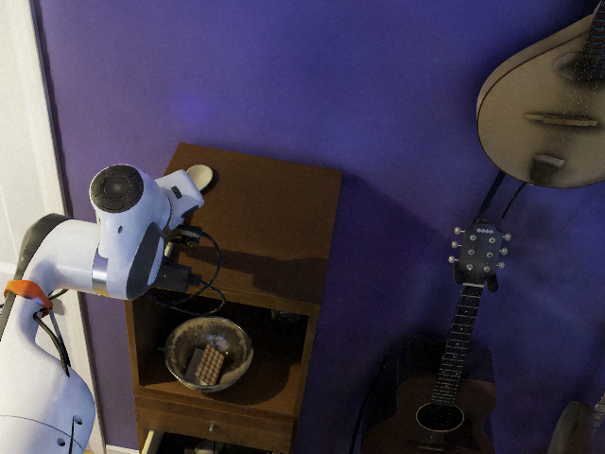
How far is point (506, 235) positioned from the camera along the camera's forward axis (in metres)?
1.40

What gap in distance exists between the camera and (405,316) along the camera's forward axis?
1787 millimetres

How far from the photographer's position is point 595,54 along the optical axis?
45.32 inches

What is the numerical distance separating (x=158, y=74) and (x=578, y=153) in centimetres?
85.6

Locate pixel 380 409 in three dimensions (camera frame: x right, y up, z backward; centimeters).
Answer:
(21.2, -49.5, -183.8)

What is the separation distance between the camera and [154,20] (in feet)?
4.39

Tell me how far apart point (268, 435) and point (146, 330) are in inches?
13.99

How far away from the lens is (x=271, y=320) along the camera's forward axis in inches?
64.43

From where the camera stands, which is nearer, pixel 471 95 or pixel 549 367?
pixel 471 95

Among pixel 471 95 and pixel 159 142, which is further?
pixel 159 142

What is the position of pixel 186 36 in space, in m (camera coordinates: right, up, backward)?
(-0.232, 0.381, -1.351)

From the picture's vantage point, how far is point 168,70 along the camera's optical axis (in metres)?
1.41

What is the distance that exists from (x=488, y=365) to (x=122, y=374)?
44.90 inches

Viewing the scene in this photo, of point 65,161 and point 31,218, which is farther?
point 31,218

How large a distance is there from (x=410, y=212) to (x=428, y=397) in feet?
1.65

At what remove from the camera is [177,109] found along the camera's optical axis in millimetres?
1467

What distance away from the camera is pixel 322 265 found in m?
1.26
